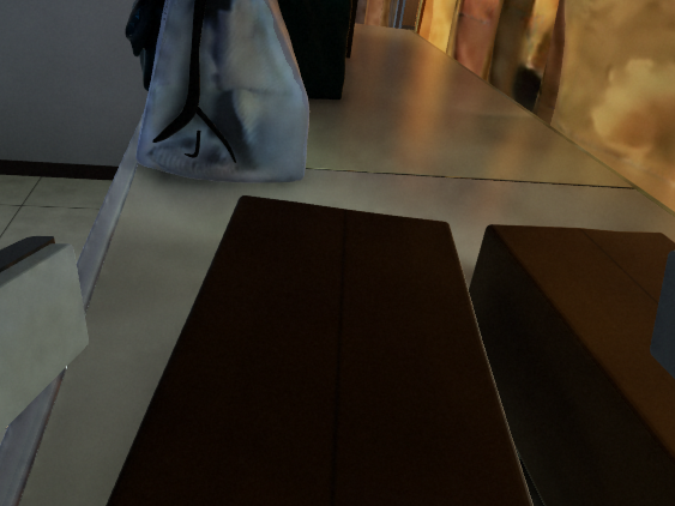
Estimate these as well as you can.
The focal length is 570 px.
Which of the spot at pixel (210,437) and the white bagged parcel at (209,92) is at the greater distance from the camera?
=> white bagged parcel at (209,92)
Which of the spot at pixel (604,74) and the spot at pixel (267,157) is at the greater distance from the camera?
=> spot at pixel (604,74)
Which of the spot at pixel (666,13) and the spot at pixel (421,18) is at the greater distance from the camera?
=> spot at pixel (421,18)
